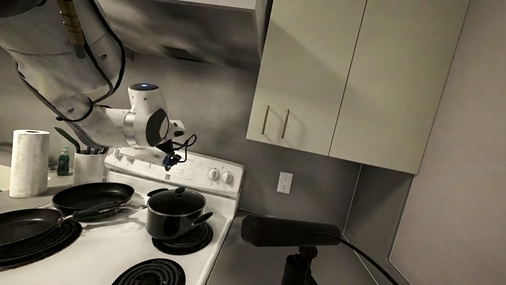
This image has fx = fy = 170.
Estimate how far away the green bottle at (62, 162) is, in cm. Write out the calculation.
True span ≈ 16.9 cm
Endpoints: (62, 176), (63, 146)
Apparent span = √((63 − 62)² + (176 − 146)²) = 30 px
Depth = focal length × true span / apparent span = 170 × 16.9 / 30 = 95.8 cm
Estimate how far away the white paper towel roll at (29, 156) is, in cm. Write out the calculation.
True span ≈ 29.4 cm
Endpoints: (28, 197), (31, 130)
Apparent span = √((31 − 28)² + (197 − 130)²) = 67 px
Depth = focal length × true span / apparent span = 170 × 29.4 / 67 = 74.6 cm
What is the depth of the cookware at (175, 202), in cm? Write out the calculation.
True span ≈ 22.4 cm
Endpoints: (149, 209), (204, 196)
Apparent span = √((204 − 149)² + (209 − 196)²) = 57 px
Depth = focal length × true span / apparent span = 170 × 22.4 / 57 = 66.8 cm
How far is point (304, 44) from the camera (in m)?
0.569
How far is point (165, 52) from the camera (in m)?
0.880
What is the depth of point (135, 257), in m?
0.548
